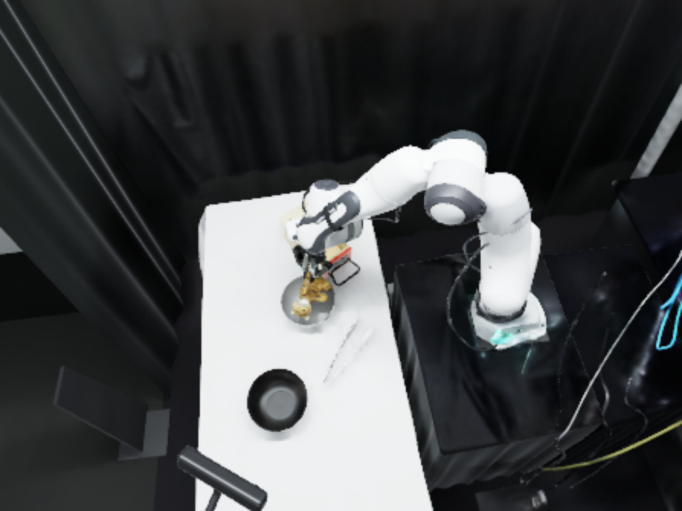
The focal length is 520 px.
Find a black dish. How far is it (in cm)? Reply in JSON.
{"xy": [287, 404], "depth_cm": 150.2}
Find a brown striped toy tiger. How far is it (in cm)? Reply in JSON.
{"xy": [315, 290], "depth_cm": 160.5}
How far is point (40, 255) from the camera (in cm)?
140.5
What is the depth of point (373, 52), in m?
1.741
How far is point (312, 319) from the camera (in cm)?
165.3
